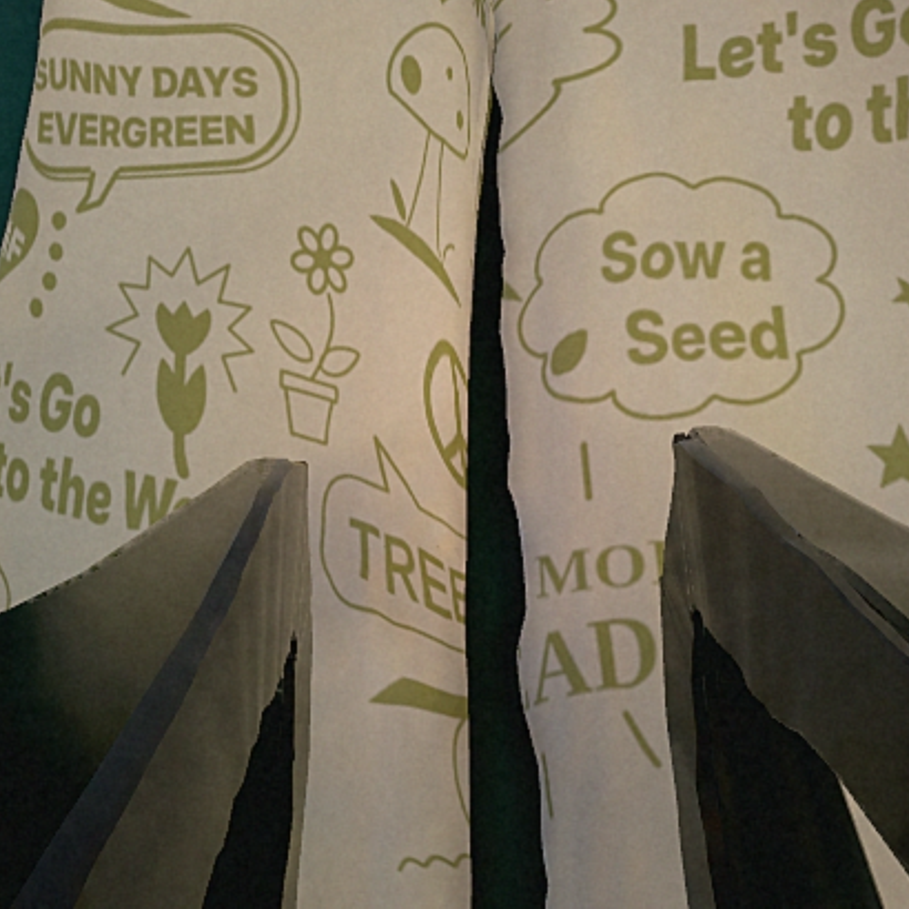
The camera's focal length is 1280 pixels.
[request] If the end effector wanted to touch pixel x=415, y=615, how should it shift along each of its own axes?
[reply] left: 0.6 cm / down: 6.9 cm / forward: 7.6 cm
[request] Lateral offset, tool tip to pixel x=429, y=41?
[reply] left: 0.4 cm
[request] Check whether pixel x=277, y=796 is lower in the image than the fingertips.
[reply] yes
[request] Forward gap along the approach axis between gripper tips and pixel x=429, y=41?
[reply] 15.9 cm
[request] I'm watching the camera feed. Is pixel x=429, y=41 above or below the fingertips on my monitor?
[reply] above
